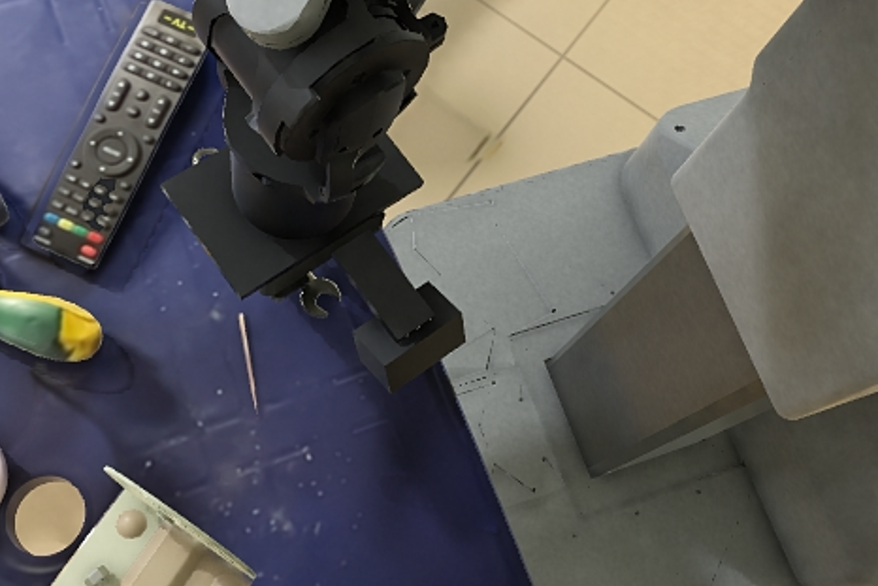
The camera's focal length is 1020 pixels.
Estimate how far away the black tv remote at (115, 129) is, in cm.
57.9
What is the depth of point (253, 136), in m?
0.400
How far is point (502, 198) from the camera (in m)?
1.059
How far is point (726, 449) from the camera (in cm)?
99.0
